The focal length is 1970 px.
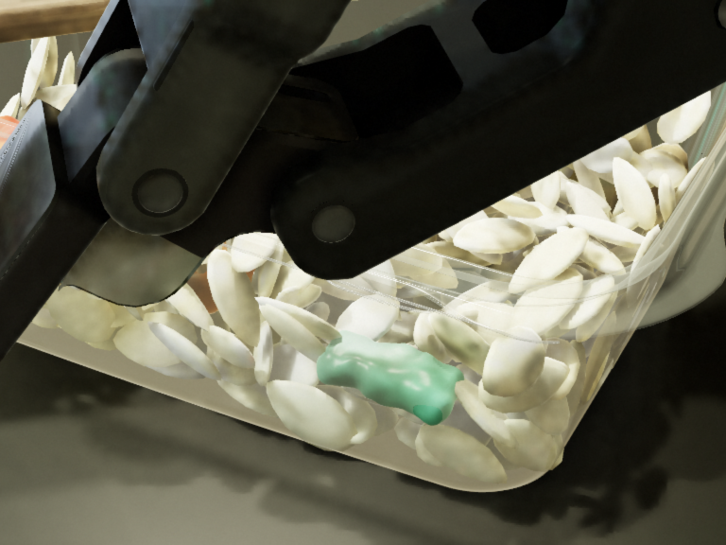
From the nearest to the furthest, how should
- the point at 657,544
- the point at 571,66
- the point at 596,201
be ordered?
the point at 571,66
the point at 657,544
the point at 596,201

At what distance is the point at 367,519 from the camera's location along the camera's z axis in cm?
36.6

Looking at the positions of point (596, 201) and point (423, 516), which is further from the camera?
point (596, 201)

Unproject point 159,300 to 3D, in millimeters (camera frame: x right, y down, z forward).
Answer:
(-22, 3, 214)

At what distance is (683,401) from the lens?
398 millimetres

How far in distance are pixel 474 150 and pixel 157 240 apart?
0.115 feet

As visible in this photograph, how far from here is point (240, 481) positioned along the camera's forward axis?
1.223ft

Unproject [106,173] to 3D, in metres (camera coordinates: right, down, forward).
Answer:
(-0.026, -0.010, 0.199)

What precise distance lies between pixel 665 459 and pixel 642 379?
0.97 inches

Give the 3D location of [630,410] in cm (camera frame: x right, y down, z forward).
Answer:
(5.4, 2.8, 39.5)

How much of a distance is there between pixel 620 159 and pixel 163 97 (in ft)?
0.703

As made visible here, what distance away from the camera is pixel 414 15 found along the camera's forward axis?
22.4 cm

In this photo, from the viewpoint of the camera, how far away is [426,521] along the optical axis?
366mm

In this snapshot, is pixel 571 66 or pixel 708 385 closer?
pixel 571 66

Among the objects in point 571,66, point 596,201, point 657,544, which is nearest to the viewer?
point 571,66

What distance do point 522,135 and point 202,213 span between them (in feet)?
0.113

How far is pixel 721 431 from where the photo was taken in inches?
15.40

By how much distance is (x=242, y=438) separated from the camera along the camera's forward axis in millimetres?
383

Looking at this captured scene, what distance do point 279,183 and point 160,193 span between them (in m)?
0.014

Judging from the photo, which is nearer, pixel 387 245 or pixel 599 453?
pixel 387 245

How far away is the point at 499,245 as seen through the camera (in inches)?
14.74

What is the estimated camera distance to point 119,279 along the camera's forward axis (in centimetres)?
21.1

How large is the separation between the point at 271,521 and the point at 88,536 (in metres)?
0.034
